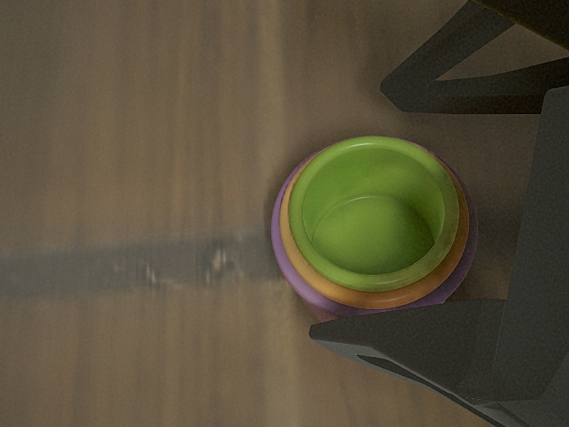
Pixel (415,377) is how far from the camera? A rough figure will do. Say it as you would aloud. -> Twenty centimetres
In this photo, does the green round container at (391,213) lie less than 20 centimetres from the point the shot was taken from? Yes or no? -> No
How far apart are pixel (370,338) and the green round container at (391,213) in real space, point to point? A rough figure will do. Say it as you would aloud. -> Nine centimetres
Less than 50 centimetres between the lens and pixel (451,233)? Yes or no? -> Yes
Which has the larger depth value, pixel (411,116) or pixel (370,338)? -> Pixel (411,116)
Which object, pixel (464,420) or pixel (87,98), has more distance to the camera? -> Pixel (87,98)
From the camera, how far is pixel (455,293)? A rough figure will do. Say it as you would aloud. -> Twenty-six centimetres
